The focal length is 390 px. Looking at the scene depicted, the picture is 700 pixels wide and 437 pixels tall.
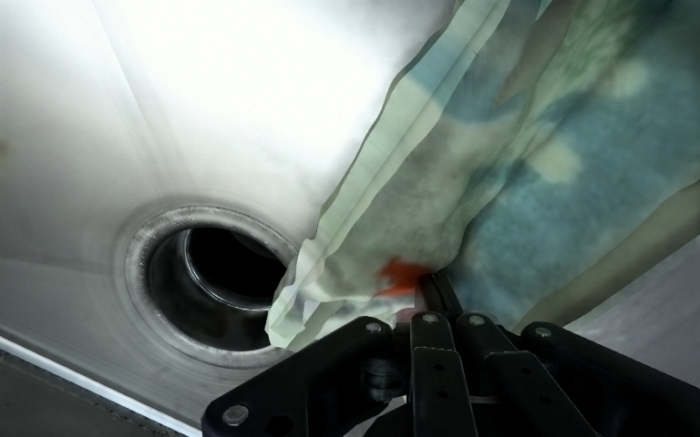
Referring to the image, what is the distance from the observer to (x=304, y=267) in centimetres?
15.6

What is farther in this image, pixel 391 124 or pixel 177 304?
pixel 177 304

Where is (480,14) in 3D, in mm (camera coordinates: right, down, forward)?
(34, -53, 101)

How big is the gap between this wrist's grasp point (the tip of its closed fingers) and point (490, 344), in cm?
6.0

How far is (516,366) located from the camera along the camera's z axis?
94mm

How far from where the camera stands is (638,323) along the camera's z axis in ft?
0.635

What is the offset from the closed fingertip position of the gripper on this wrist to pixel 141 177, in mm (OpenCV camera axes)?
(-137, -52, 23)

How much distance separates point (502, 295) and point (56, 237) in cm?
22.9

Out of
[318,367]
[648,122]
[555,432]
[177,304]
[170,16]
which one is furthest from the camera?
[177,304]

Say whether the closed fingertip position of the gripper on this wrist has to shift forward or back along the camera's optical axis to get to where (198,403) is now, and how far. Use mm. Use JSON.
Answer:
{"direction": "forward", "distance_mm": 88}

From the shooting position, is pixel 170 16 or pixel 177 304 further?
pixel 177 304

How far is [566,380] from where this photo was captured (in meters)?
0.120

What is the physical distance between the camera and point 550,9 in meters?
0.094

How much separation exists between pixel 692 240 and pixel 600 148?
0.038 metres

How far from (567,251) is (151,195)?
0.617ft

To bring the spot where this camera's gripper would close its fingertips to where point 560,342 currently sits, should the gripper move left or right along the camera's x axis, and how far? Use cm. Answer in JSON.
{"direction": "right", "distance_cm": 2.6}

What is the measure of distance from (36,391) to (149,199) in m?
0.149

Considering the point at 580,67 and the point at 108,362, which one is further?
the point at 108,362

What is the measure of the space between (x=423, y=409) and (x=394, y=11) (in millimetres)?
134

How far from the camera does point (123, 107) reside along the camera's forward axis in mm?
177

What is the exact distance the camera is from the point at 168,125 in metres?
0.178

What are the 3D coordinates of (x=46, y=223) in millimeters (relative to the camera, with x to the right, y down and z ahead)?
(-163, 3, 210)

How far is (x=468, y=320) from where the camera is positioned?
123 mm

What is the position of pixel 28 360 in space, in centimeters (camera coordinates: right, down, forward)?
(-20.1, 8.9, 24.4)

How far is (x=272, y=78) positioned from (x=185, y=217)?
0.283 feet

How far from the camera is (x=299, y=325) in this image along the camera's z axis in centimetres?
16.5

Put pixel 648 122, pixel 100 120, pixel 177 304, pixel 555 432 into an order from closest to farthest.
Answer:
pixel 555 432 < pixel 648 122 < pixel 100 120 < pixel 177 304
